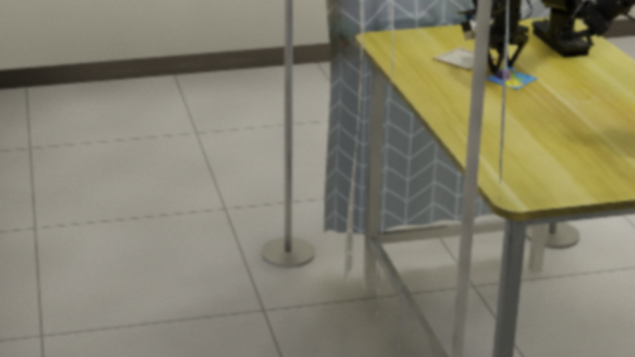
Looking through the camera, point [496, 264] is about 11 feet away.
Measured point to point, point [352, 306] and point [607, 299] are 2 feet apart.
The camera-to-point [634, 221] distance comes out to 12 feet.
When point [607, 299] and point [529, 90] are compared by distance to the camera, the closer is point [529, 90].
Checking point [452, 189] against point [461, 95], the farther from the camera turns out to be point [452, 189].
